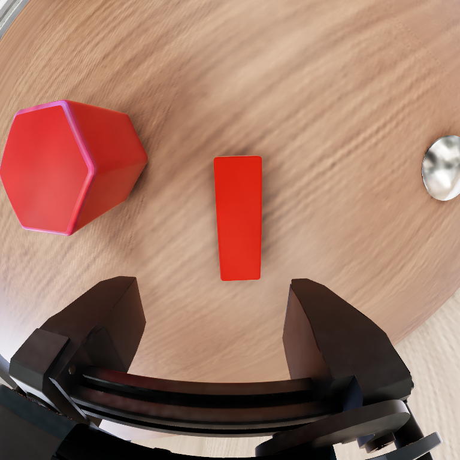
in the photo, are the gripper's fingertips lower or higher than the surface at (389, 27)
lower
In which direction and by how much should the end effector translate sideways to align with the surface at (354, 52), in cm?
6.0 cm to the right
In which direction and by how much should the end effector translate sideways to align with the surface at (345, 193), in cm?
5.6 cm to the right
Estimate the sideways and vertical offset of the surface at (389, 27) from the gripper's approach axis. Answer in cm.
8.2 cm to the right, then 12.1 cm up
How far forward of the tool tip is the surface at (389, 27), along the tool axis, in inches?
about 0.9 in
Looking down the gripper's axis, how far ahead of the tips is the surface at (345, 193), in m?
about 0.023 m
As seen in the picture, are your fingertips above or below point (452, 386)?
above
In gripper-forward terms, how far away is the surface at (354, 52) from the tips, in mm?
about 23 mm
